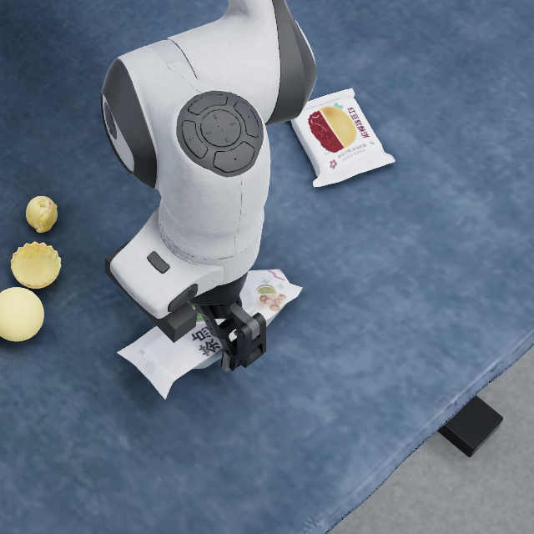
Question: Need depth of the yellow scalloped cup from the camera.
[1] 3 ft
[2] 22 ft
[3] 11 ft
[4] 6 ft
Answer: 4

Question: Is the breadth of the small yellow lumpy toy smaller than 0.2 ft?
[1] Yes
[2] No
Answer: 1

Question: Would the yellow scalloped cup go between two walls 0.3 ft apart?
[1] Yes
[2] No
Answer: 1

